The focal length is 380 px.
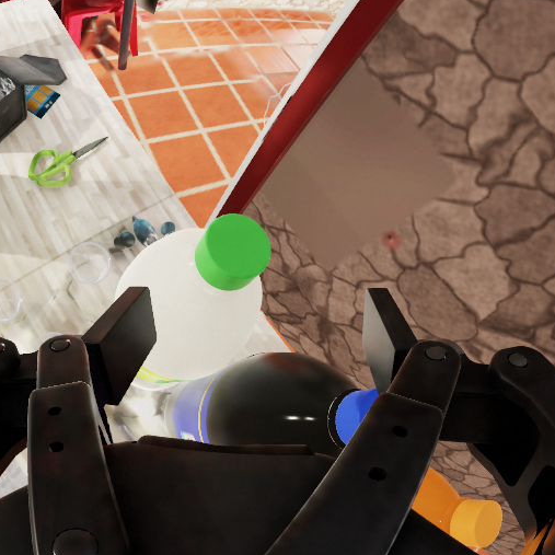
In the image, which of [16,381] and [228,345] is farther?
[228,345]

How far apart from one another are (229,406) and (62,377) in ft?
0.519

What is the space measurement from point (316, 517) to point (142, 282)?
0.169 m

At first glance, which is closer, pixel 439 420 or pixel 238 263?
pixel 439 420

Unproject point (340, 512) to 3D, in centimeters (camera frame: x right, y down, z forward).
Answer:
(0.7, 2.9, 3.9)

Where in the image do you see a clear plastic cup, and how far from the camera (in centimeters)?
(8, 300), 37.4 centimeters

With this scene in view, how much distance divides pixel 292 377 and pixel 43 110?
547 millimetres

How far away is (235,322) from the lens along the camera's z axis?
0.629ft

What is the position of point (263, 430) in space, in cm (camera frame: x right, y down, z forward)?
(-0.8, 8.3, 19.1)

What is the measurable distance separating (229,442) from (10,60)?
62.3 cm

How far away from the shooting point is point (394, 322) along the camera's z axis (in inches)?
3.77

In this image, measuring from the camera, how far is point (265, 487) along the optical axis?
5.0 cm

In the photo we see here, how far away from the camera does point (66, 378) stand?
0.067m

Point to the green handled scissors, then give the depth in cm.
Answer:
(59, 159), 44.9 cm

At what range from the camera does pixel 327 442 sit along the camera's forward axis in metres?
0.175

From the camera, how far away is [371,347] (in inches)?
4.34

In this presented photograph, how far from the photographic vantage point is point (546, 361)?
0.218ft

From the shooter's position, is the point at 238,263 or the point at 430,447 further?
the point at 238,263

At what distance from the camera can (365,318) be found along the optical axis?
0.120 metres
